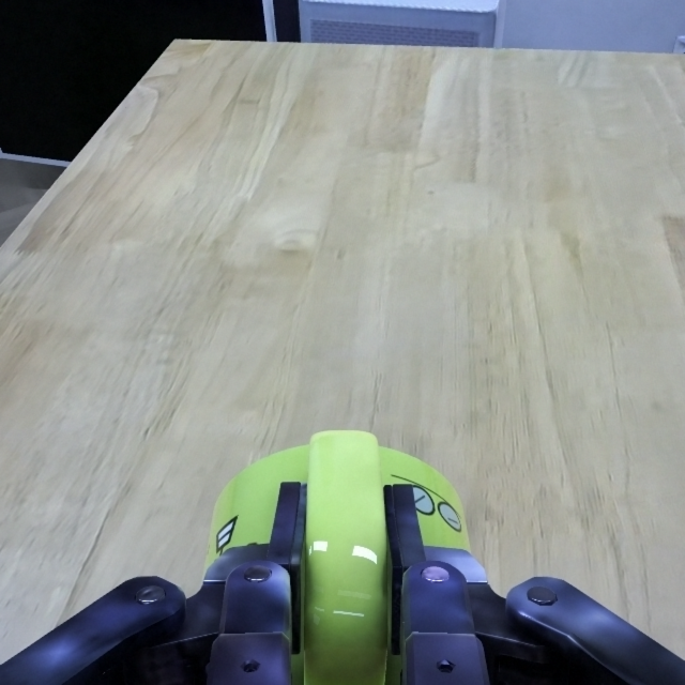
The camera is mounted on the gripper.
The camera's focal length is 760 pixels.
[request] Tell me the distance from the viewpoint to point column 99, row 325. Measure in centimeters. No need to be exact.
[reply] 40 cm.
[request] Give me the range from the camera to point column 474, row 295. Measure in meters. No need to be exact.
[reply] 0.41 m.
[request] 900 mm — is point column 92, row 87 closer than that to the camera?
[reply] Nope.
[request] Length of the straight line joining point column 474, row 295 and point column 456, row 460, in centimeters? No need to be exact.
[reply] 11 cm.
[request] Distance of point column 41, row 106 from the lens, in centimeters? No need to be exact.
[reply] 162 cm.
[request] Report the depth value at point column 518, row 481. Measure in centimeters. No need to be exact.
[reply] 32 cm.
